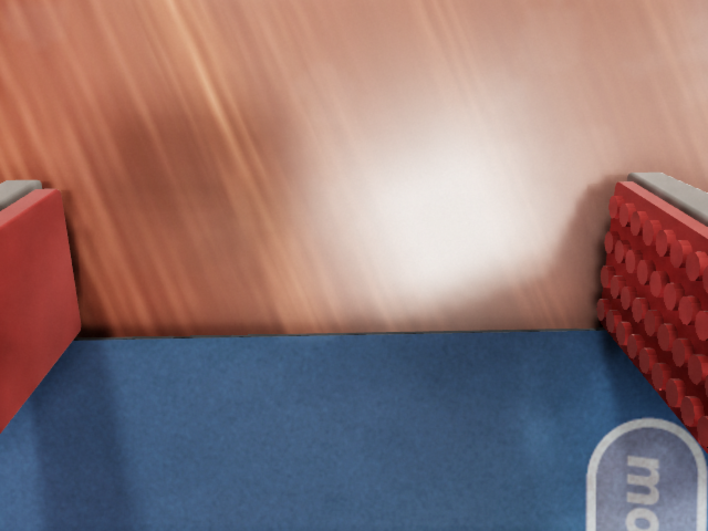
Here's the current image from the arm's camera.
**The spot at (x=225, y=290) is how far from the camera?**
Approx. 107mm.

**distance from camera to the spot at (x=372, y=218)?**
Approx. 107mm.

**Does the spot at (x=544, y=137) sit beyond the 40mm mark from the camera? Reply YES or NO.**
YES.

**Estimate the distance from the camera to the spot at (x=449, y=214).**
Approx. 107mm.

